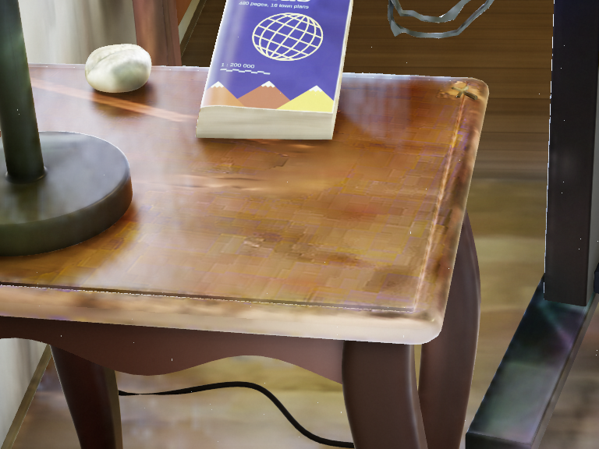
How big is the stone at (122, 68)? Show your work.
Real span ≈ 5.4 cm
Edge pixels: (85, 68), (151, 68)
Span in the image = 151 - 85 = 66 px
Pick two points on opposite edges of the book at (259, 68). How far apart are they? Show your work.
Real span ≈ 10.4 cm
Edge pixels: (209, 68), (343, 70)
Span in the image = √((343 - 209)² + (70 - 68)²) = 134 px
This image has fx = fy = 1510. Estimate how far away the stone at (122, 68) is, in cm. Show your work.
Depth = focal length · real span / span in the image = 1510 · 5.4 / 66 = 123.5 cm
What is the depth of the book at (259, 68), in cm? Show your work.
Depth = focal length · real span / span in the image = 1510 · 10.4 / 134 = 117.2 cm
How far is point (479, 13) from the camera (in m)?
1.40
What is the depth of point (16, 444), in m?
1.68
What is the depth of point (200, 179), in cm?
110.8
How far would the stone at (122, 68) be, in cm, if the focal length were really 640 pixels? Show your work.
Depth = focal length · real span / span in the image = 640 · 5.4 / 66 = 52.4 cm
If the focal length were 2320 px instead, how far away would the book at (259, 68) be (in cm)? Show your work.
Depth = focal length · real span / span in the image = 2320 · 10.4 / 134 = 180.1 cm
